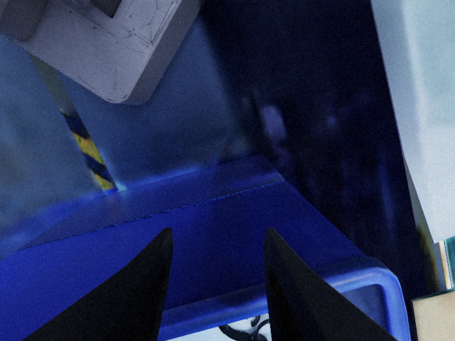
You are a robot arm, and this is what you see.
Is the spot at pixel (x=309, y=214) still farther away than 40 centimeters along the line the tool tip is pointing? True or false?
false
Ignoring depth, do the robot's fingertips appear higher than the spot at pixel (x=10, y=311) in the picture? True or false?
True.
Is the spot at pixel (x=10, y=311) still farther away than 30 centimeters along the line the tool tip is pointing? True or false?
false
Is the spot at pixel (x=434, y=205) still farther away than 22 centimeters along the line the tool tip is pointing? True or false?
false
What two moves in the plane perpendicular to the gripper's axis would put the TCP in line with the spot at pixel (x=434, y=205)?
Move the gripper 18.7 centimeters right and 5.6 centimeters down.
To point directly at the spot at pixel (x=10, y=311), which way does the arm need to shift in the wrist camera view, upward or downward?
Looks like down.
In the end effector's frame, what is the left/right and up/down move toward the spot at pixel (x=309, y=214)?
To center the spot at pixel (x=309, y=214) on the tool axis, the gripper moves 13.1 centimeters right and 17.5 centimeters down.
